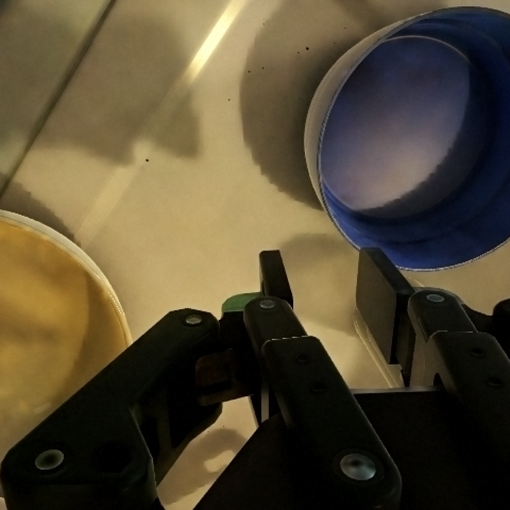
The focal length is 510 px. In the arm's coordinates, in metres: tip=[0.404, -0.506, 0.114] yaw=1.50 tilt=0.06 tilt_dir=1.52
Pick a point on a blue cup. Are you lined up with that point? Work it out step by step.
Blue cup: at (472, 107)
Spot straight below the gripper: (272, 195)
Offset right in the image ~ 0.097 m
Offset up in the image ~ 0.040 m
Image right, in the arm's axes = (cos(yaw), sin(yaw)) = (cos(1.50), sin(1.50)) = (0.071, 0.997)
Image up, in the arm's axes = (-sin(yaw), cos(yaw)) = (-0.997, 0.071)
Move = offset right * image right + offset up * image up = 0.097 * (0.071, 0.997) + 0.040 * (-0.997, 0.071) = (-0.033, 0.100) m
New position = tip + move = (0.404, -0.506) + (-0.033, 0.100) = (0.371, -0.406) m
Length of the move = sqrt((-0.033)**2 + 0.100**2) = 0.105 m
Lined up (within 0.02 m)? 0.105 >= 0.02, so no
